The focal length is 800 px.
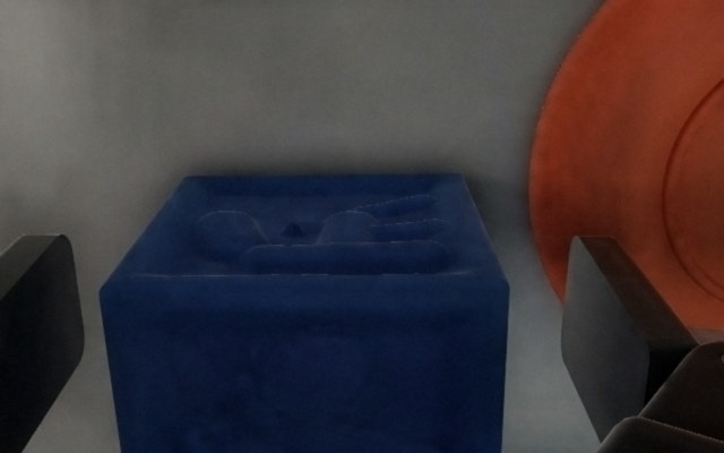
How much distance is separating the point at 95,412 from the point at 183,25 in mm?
85

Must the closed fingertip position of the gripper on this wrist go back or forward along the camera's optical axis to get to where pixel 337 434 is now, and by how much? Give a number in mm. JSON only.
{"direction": "back", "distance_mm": 25}

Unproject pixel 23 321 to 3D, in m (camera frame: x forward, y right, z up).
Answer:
(0.109, -0.046, -0.013)

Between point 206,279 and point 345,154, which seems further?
point 345,154

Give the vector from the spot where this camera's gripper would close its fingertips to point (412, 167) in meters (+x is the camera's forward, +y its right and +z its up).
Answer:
(0.015, 0.016, 0.017)

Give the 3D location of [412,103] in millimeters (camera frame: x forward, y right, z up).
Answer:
(149, 9, 23)

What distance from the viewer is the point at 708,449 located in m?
0.063

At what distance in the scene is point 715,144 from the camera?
0.468ft

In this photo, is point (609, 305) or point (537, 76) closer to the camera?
point (609, 305)

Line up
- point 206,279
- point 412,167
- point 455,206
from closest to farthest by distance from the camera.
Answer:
point 206,279, point 455,206, point 412,167

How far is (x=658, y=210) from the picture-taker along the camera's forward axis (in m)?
0.147

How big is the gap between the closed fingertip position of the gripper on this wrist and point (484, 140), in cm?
3.9

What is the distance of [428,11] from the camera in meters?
0.143

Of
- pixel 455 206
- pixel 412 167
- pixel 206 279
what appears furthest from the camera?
pixel 412 167

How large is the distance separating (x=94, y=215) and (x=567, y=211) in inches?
3.58

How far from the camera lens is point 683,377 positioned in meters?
0.080

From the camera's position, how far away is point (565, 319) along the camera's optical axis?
12.9 centimetres

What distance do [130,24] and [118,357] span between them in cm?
6.6

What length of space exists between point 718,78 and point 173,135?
0.098 meters

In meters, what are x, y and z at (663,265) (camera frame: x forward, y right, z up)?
(0.151, 0.057, -0.007)

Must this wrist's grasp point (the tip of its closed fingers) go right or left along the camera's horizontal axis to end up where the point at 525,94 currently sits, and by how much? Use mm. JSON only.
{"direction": "right", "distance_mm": 37}

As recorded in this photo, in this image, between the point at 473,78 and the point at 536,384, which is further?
the point at 536,384

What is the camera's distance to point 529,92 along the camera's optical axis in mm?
148

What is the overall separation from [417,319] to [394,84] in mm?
57

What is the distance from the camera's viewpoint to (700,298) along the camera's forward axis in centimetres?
15.3

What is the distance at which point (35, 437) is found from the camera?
17.5 cm
